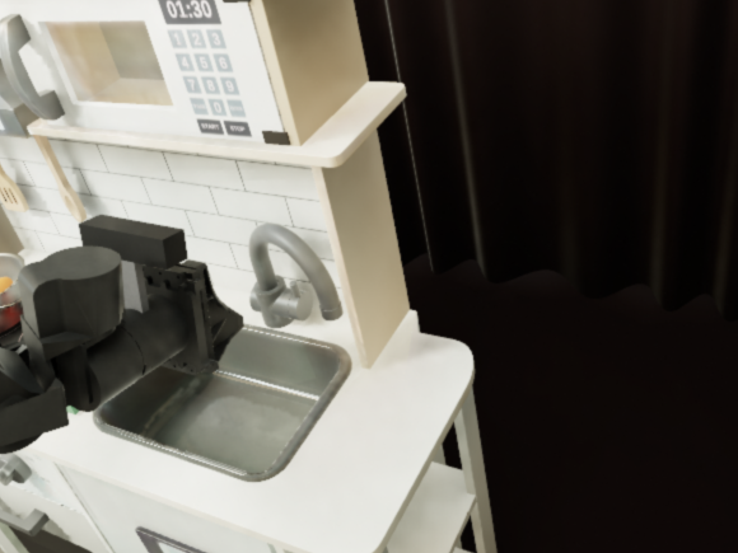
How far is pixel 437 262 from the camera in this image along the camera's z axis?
1.759 meters

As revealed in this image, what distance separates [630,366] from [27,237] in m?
1.051

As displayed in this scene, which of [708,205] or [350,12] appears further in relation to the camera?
[708,205]

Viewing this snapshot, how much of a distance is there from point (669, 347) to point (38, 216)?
1.114 meters

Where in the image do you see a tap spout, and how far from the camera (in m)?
(328, 309), 0.750 m

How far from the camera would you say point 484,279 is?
1.742m

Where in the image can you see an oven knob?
(22,473)

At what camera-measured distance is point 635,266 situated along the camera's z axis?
1.602 m

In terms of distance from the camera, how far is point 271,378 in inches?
34.26

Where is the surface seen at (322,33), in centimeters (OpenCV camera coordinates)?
(-3.6, -18.8, 60.9)

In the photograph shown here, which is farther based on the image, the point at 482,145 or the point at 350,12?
the point at 482,145

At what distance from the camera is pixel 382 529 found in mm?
630

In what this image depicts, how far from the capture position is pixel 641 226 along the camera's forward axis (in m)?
1.542

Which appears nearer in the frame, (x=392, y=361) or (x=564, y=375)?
(x=392, y=361)

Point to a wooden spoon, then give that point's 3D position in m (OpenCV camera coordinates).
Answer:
(51, 158), at (-0.362, -0.135, 0.897)

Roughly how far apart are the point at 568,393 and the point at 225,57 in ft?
3.415

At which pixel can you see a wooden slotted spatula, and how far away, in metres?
[1, 186], 0.985 metres

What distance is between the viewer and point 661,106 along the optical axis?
4.435 ft

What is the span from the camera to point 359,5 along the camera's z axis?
147.7cm

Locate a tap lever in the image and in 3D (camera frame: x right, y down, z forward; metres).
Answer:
[304, 303], at (-0.069, 0.029, 0.837)

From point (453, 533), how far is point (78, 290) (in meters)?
0.480

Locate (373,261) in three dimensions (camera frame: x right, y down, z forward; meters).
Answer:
(0.004, -0.014, 0.748)
